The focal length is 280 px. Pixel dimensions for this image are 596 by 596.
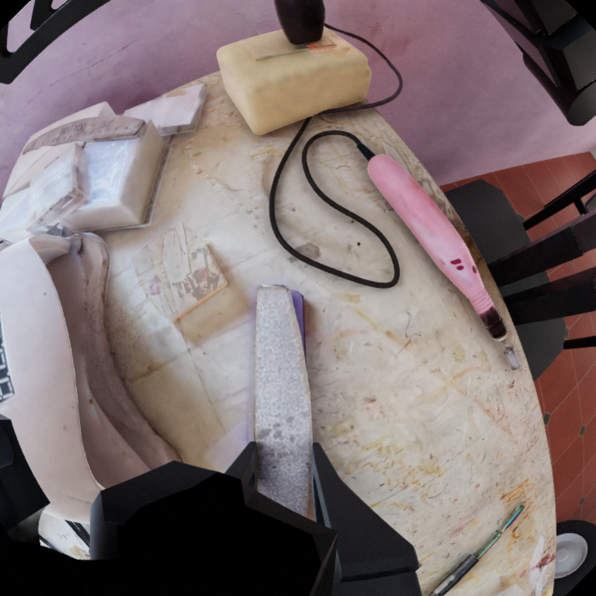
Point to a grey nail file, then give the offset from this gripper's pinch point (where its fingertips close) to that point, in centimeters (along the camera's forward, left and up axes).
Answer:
(280, 363), offset (0.6, 0.2, 4.3)

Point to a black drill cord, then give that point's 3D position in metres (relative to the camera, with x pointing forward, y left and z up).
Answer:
(351, 278), at (0.154, -0.031, 0.011)

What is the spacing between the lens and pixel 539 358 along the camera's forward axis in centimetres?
56.8

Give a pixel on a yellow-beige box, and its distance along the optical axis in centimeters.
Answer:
(289, 74), 13.3 centimeters

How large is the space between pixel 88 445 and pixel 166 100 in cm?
27.7

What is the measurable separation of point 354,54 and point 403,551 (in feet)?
0.820

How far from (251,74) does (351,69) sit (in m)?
0.071

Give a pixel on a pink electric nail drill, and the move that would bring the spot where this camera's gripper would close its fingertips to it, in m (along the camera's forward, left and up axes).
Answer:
[402, 199], offset (0.031, -0.068, 0.131)

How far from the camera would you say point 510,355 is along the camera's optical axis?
13.6cm

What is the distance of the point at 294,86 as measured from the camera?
142 mm

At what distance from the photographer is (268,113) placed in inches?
6.16

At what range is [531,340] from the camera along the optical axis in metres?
0.578

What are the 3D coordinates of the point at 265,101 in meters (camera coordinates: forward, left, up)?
(0.145, 0.021, 0.126)

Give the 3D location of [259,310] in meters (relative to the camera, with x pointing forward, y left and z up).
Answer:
(0.129, 0.018, -0.006)

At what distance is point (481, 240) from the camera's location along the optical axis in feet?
2.065

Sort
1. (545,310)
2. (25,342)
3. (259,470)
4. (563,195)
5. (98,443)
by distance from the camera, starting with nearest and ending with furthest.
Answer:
(25,342) < (259,470) < (98,443) < (545,310) < (563,195)

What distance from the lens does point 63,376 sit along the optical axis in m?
0.074

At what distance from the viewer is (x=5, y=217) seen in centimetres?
13.6

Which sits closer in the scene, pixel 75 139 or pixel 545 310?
pixel 75 139

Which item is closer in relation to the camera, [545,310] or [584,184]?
[545,310]
